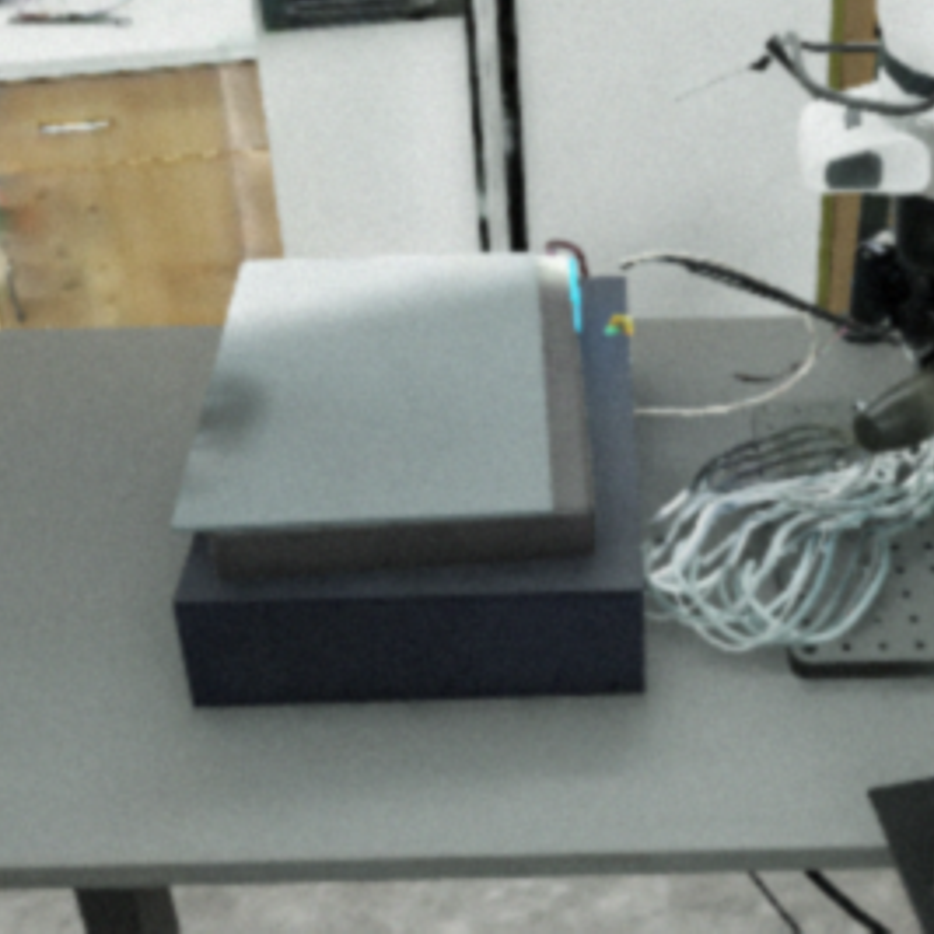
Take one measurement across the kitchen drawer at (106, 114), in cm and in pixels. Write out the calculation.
Actual span ~ 14.3 cm
Edge pixels: (102, 73), (111, 164)
Span in pixels = sqrt((111 - 102)**2 + (164 - 73)**2) = 91 px
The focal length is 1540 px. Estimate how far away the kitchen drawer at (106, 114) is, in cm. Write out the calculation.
Depth = focal length * actual span / span in pixels = 1540 * 14.3 / 91 = 242.0 cm
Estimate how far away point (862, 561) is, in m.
1.123
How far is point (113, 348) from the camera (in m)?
1.406
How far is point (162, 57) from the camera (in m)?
2.273
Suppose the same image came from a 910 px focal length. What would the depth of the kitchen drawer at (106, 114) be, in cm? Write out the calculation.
Depth = focal length * actual span / span in pixels = 910 * 14.3 / 91 = 143.0 cm
